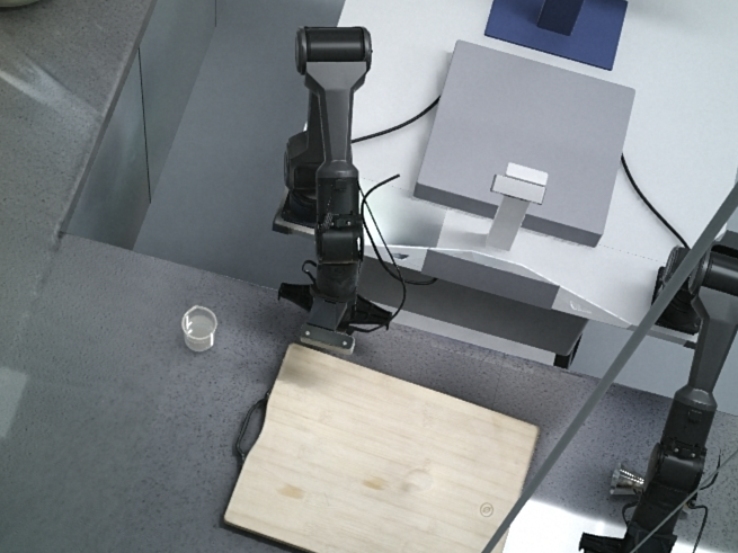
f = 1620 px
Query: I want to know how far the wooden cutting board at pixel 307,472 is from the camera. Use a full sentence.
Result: The wooden cutting board at pixel 307,472 sits about 2.23 m away.
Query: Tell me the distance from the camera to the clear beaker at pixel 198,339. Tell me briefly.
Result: Approximately 2.25 m.
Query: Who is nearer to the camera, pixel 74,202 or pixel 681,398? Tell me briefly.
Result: That would be pixel 681,398.
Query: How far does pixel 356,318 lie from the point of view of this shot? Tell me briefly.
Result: I'd estimate 2.25 m.
